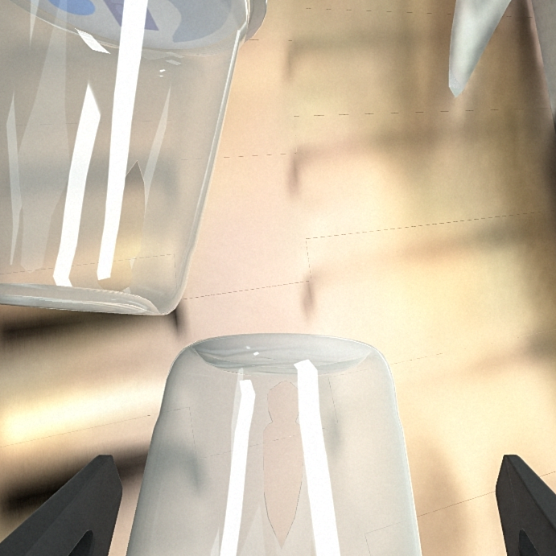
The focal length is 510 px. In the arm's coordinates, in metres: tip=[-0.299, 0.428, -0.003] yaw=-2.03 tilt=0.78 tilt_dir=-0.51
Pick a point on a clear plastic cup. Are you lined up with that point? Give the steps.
Clear plastic cup: at (93, 117)
Where the gripper would land if lowered straight down: (307, 461)
Offset right in the picture: about -0.042 m
Offset up in the picture: about 0.069 m
Picture right, in the arm's axes = (cos(yaw), sin(yaw)) = (cos(-2.03), sin(-2.03)) = (-0.443, -0.896)
Picture up, in the arm's axes = (-sin(yaw), cos(yaw)) = (0.896, -0.443)
Move = offset right * picture right + offset up * picture up = -0.042 * (-0.443, -0.896) + 0.069 * (0.896, -0.443) = (0.080, 0.007) m
Goal = tip + move = (-0.299, 0.428) + (0.080, 0.007) = (-0.219, 0.435) m
Distance to move = sqrt(0.080^2 + 0.007^2) = 0.080 m
Lined up (within 0.02 m)? 0.080 >= 0.02, so no
